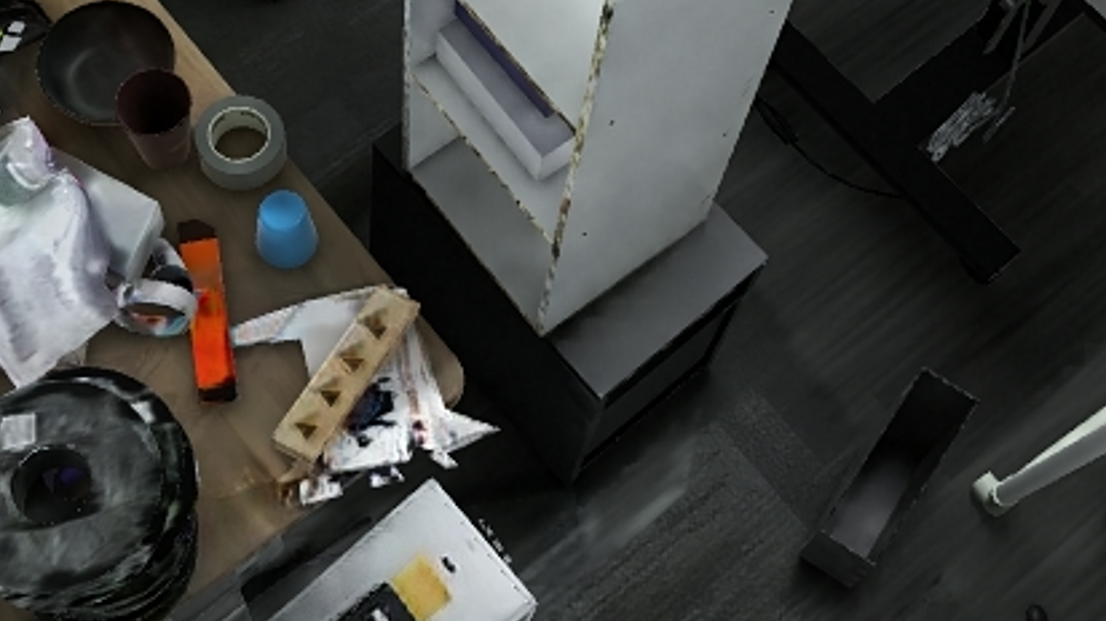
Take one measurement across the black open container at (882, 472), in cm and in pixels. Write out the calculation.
Real size ≈ 10.6 cm
Edge pixels: (857, 457), (918, 496)
Size in the image = √((918 - 857)² + (496 - 457)²) = 72 px
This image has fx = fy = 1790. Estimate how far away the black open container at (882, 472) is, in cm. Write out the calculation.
Depth = focal length · real size / size in the image = 1790 · 10.6 / 72 = 263.5 cm
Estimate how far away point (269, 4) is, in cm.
315.0
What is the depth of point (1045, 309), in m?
2.972
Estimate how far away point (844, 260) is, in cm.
299.2
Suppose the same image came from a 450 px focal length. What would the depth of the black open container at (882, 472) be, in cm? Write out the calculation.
Depth = focal length · real size / size in the image = 450 · 10.6 / 72 = 66.2 cm
